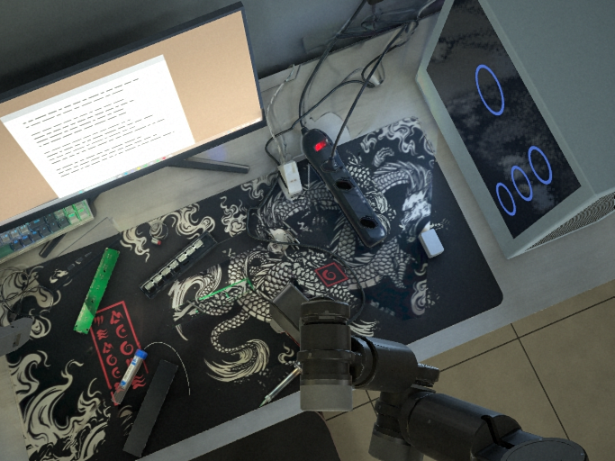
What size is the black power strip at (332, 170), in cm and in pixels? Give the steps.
True size ≈ 26.5 cm
Edges: (306, 127), (376, 244)
Size in pixels = √((376 - 306)² + (244 - 127)²) = 136 px
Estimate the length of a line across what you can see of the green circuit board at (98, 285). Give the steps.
True size ≈ 16.1 cm
Edges: (80, 333), (113, 249)
Size in pixels = √((113 - 80)² + (333 - 249)²) = 90 px
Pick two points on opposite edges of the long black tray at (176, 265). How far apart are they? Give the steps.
True size ≈ 16.4 cm
Edges: (144, 293), (212, 236)
Size in pixels = √((212 - 144)² + (293 - 236)²) = 89 px
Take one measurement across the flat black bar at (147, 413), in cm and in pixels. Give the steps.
True size ≈ 16.7 cm
Edges: (131, 453), (169, 362)
Size in pixels = √((169 - 131)² + (453 - 362)²) = 99 px
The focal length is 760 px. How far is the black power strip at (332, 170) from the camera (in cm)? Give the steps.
Distance = focal length × true size / size in pixels = 760 × 26.5 / 136 = 148.1 cm
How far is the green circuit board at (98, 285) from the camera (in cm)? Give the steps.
Distance = focal length × true size / size in pixels = 760 × 16.1 / 90 = 136.0 cm
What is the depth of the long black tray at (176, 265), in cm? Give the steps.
Distance = focal length × true size / size in pixels = 760 × 16.4 / 89 = 140.0 cm
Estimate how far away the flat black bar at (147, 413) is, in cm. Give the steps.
Distance = focal length × true size / size in pixels = 760 × 16.7 / 99 = 128.2 cm
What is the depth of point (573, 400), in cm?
205.5
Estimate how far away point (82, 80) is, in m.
1.110
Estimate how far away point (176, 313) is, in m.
1.386
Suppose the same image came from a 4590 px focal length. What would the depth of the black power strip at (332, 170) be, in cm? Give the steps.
Distance = focal length × true size / size in pixels = 4590 × 26.5 / 136 = 894.4 cm
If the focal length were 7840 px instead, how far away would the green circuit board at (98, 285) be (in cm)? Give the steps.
Distance = focal length × true size / size in pixels = 7840 × 16.1 / 90 = 1402.5 cm
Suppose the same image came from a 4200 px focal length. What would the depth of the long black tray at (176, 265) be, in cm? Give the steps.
Distance = focal length × true size / size in pixels = 4200 × 16.4 / 89 = 773.9 cm
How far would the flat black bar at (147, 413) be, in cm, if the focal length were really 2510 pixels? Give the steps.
Distance = focal length × true size / size in pixels = 2510 × 16.7 / 99 = 423.4 cm
